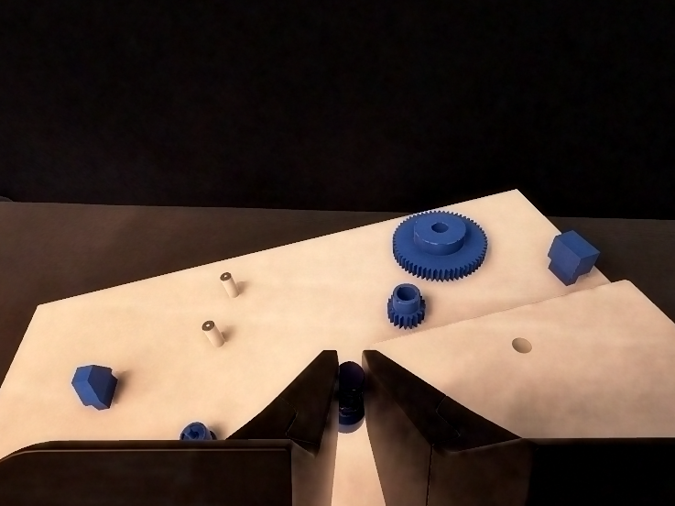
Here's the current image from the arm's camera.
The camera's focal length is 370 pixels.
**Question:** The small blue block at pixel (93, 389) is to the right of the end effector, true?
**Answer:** No.

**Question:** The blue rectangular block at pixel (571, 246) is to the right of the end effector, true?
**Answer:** Yes.

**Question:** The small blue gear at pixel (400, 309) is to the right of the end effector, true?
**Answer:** Yes.

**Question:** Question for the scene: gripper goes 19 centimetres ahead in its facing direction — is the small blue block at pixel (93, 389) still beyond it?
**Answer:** No.

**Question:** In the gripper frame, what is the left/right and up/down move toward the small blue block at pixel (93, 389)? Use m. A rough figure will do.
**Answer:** Left: 0.13 metres, down: 0.06 metres.

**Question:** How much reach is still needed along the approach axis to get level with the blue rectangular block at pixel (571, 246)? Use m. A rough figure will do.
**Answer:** 0.11 metres.

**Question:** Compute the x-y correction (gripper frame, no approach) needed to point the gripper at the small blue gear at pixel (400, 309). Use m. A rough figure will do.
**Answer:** Right: 0.04 metres, down: 0.02 metres.

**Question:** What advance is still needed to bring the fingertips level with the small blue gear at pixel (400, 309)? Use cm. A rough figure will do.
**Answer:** 10 centimetres.

